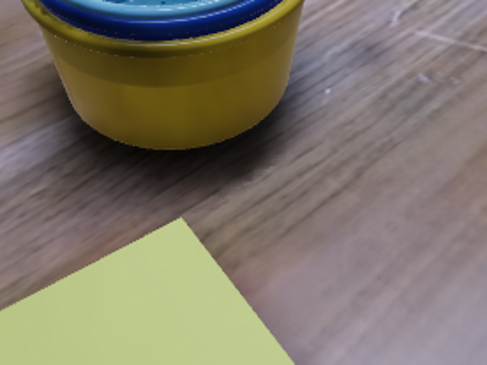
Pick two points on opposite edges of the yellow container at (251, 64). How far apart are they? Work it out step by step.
Physical span: about 7.0 cm
Edge pixels: (53, 60), (296, 37)
Span in pixels = sqrt((296 - 53)^2 + (60 - 37)^2) = 244 px
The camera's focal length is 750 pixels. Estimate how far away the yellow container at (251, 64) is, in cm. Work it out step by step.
Depth = focal length * physical span / span in pixels = 750 * 7.0 / 244 = 21.5 cm
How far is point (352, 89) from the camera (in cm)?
25.2
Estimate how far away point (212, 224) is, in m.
0.209
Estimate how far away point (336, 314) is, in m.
0.188
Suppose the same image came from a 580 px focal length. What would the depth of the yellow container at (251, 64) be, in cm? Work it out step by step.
Depth = focal length * physical span / span in pixels = 580 * 7.0 / 244 = 16.6 cm
